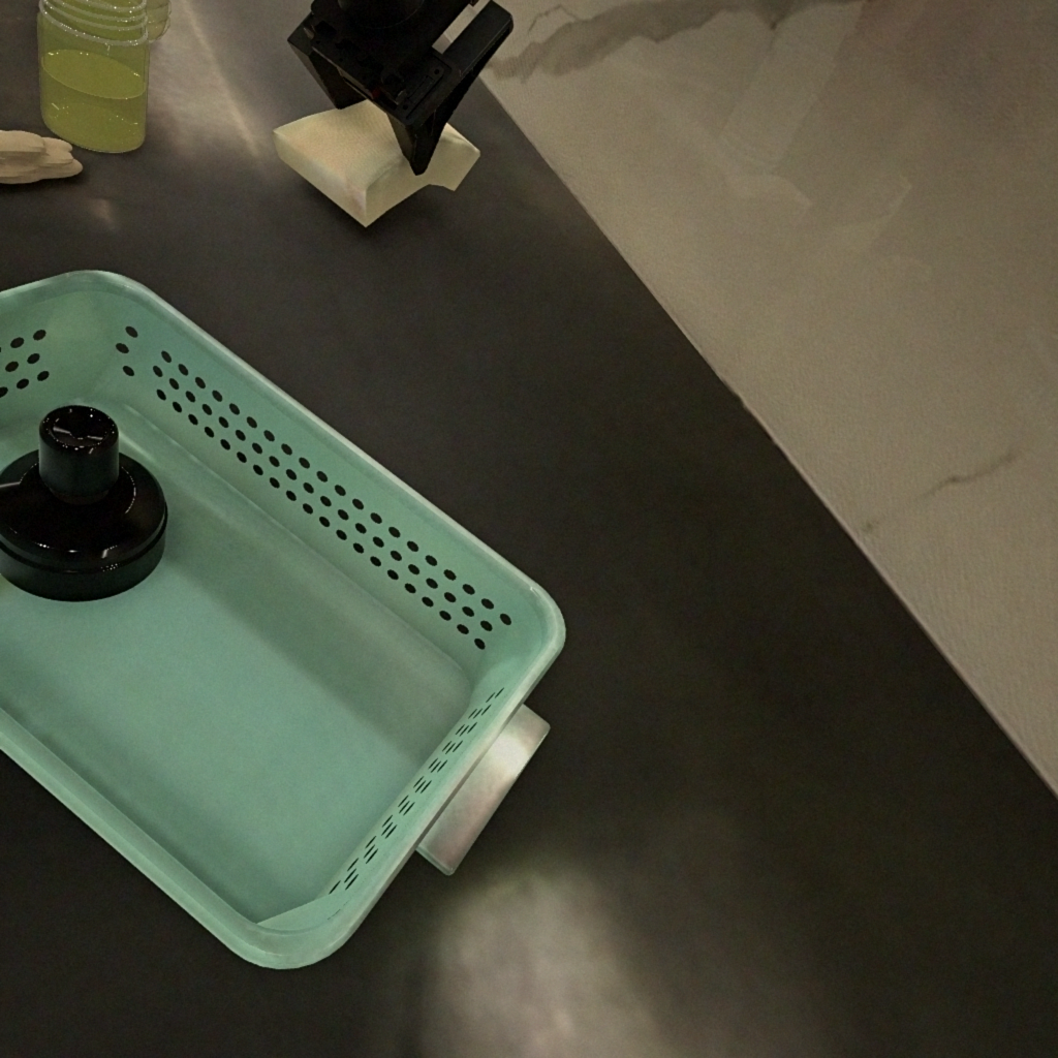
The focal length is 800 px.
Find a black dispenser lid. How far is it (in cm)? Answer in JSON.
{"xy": [66, 506], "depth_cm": 30.7}
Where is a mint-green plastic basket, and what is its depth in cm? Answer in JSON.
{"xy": [210, 715], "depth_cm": 31.0}
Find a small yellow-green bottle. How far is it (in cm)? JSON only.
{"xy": [92, 88], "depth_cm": 49.1}
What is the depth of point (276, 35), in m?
0.75
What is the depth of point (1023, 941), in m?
0.40
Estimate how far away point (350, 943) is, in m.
0.28
